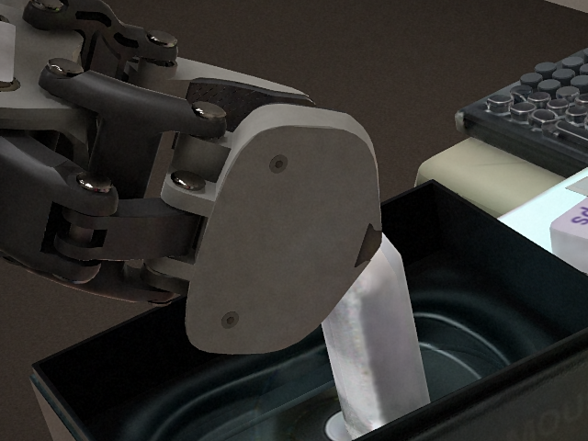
Prompt: Give me the depth of point (x=479, y=188). In mm, please.
Response: 1100 millimetres

Prompt: Find the difference in distance from the camera, point (x=446, y=344) versus point (x=209, y=292). In mm, please.
Response: 222 millimetres

Prompt: Is point (x=452, y=161) located more distant from the camera compared to point (x=146, y=35)?
Response: yes

Prompt: i need the depth for point (x=185, y=291)
In mm, please.
Response: 364 millimetres

Prompt: Estimate the camera's range to point (x=84, y=108). In mm, please.
Response: 348 millimetres

Prompt: distance from point (x=84, y=108) to point (x=479, y=188)? In mm, please.
Response: 772 millimetres

